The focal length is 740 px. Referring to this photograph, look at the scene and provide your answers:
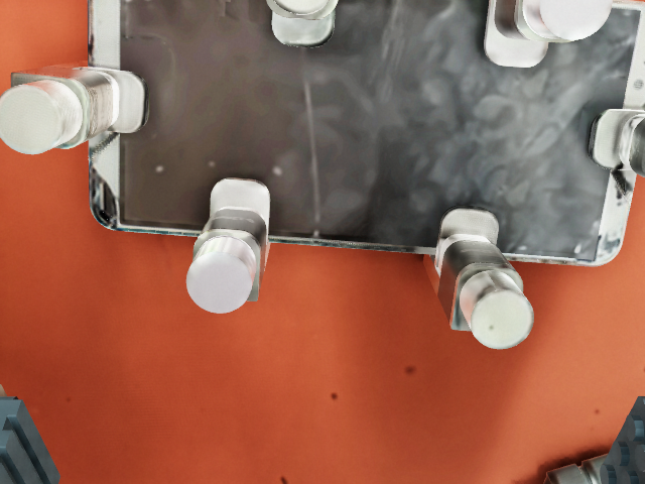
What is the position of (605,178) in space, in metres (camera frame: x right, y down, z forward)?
(0.081, -0.018, 0.213)

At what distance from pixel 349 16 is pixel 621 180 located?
9.1cm

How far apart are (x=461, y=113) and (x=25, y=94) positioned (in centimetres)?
11.3

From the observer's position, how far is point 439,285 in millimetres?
207

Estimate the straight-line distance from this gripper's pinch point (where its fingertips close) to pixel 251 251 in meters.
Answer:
0.08

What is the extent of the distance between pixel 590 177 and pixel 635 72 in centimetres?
3.1

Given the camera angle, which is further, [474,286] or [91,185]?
[91,185]

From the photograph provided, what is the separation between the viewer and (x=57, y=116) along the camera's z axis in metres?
0.16

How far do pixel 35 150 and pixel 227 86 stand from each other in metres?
0.06

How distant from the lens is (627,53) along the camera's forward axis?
203 mm

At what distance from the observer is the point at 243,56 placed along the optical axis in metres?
0.20

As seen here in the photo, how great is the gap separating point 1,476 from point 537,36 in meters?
0.14

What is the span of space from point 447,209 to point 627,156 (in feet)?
0.16

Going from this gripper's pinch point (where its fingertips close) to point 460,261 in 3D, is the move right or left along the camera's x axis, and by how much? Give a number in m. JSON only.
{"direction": "right", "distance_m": 0.035}

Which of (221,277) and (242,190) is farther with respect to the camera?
(242,190)

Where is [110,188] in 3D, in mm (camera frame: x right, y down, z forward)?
(-61, -15, 213)

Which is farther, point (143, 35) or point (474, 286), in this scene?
point (143, 35)

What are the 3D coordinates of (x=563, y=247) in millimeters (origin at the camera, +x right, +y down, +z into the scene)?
(71, 2, 218)

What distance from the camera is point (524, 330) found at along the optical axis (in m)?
0.17

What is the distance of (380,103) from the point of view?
0.678ft

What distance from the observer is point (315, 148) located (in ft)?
0.69

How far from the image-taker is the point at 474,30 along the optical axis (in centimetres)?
20.1

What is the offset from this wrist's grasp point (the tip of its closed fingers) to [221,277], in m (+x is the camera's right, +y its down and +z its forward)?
(-0.024, -0.009, 0.063)

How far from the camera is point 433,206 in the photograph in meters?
0.21
